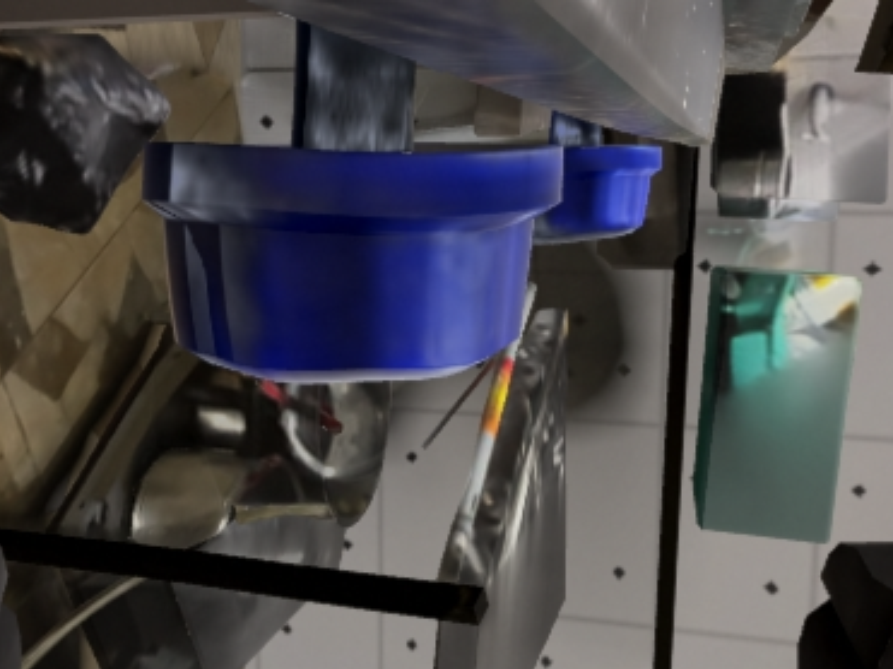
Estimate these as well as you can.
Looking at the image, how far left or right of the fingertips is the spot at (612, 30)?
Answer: For the spot at (612, 30): 0.8 in to the right.
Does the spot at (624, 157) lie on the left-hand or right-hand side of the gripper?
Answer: It's right for the spot at (624, 157).
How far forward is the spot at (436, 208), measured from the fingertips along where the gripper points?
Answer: Estimated 1.2 in.
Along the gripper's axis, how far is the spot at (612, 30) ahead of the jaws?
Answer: Approximately 1.6 in.
